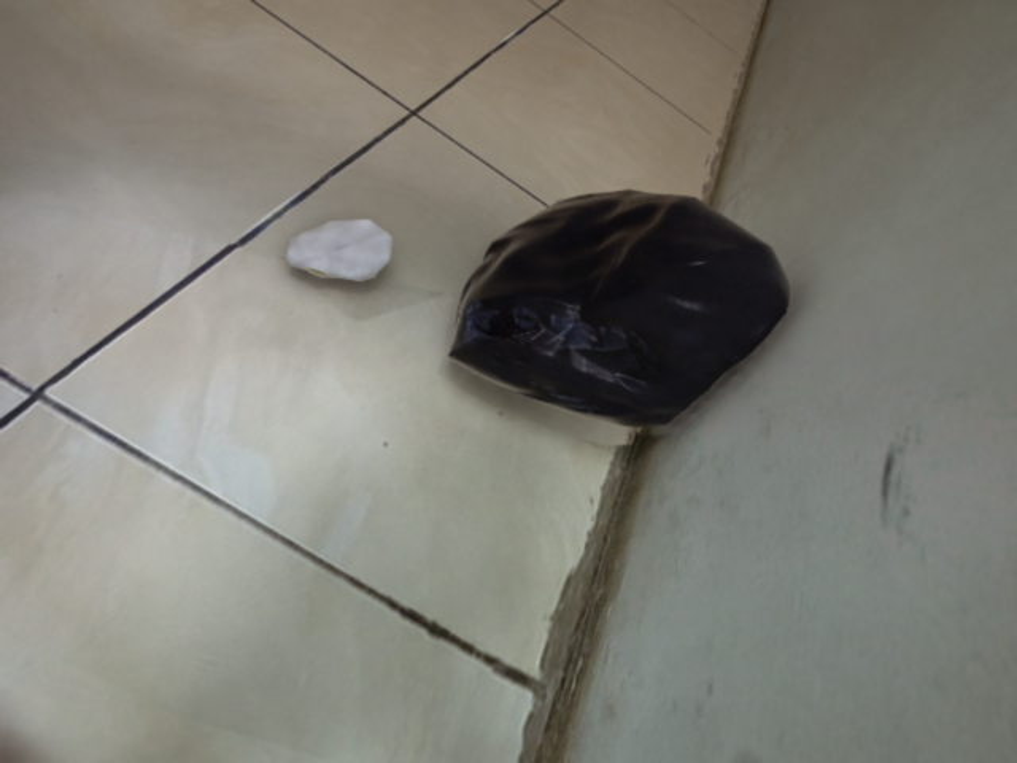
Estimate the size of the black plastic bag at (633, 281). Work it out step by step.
True size ≈ 15.9 cm
Opposite edges: (569, 411), (677, 195)
Apparent size = √((677 − 569)² + (411 − 195)²) = 241 px
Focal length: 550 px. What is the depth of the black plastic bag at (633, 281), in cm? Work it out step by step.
Depth = focal length × true size / apparent size = 550 × 15.9 / 241 = 36.3 cm
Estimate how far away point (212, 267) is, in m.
0.366
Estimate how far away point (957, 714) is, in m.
0.140
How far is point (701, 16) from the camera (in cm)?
112.2
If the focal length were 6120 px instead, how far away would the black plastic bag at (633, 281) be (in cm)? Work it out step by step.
Depth = focal length × true size / apparent size = 6120 × 15.9 / 241 = 403.8 cm
